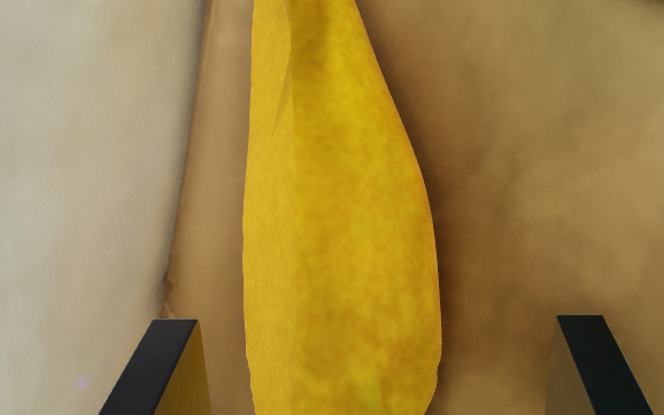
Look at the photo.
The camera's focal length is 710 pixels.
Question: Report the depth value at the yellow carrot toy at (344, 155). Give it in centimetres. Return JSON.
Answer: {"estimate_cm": 12.4}

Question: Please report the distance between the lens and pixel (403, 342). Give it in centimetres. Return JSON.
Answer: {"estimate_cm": 12.2}

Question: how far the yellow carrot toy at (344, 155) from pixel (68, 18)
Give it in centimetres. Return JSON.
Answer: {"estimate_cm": 5.2}

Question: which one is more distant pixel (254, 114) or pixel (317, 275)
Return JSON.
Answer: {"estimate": "pixel (254, 114)"}

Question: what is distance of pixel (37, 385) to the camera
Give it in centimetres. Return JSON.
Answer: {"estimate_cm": 15.0}

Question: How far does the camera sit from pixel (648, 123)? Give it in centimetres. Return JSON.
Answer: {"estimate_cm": 12.3}

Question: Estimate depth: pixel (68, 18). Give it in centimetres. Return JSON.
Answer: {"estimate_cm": 12.9}

